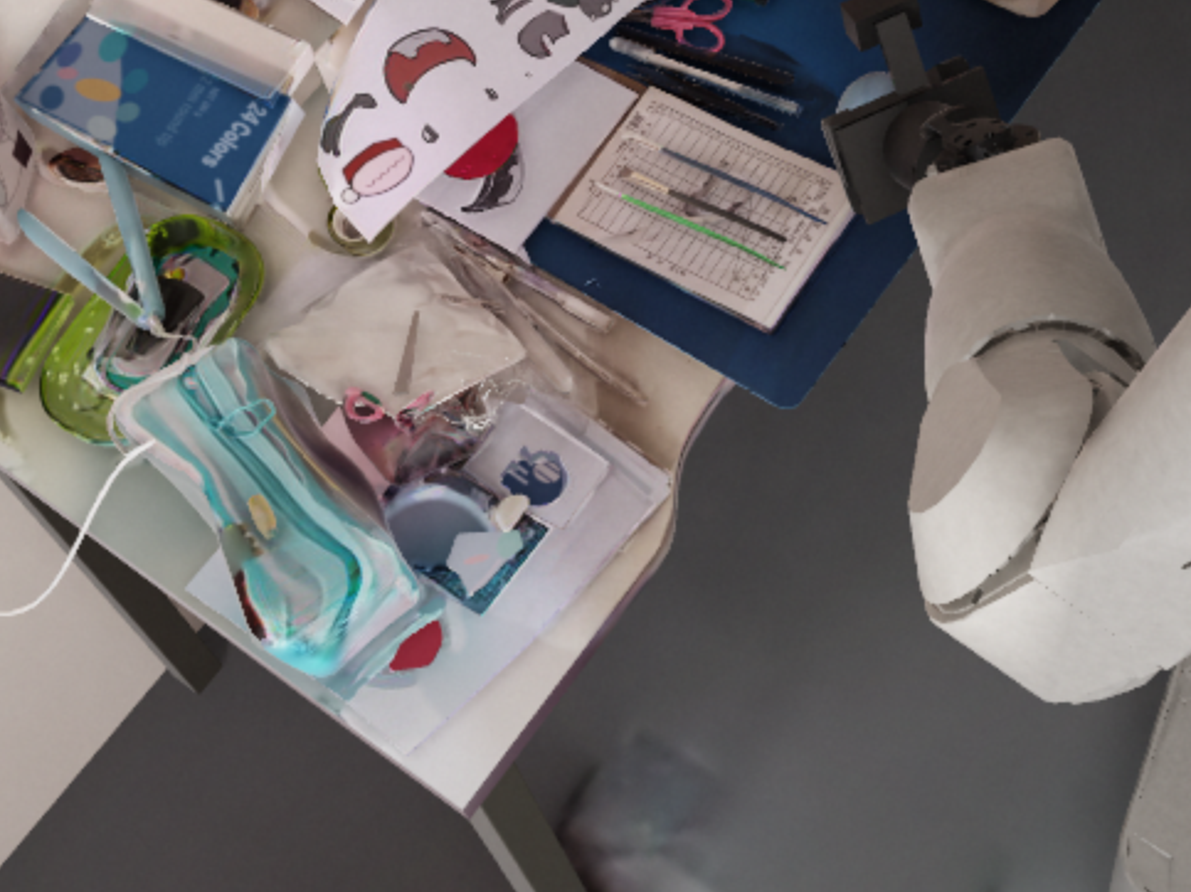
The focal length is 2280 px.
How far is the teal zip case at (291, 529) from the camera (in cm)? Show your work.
Physical size ≈ 20.8 cm
Endpoints: (186, 364), (365, 645)
Size in pixels = sqrt((365 - 186)^2 + (645 - 364)^2) = 333 px
Depth = focal length * physical size / size in pixels = 2280 * 20.8 / 333 = 142.4 cm
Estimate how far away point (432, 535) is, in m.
1.434
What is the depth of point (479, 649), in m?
1.393
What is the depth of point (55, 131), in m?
1.633
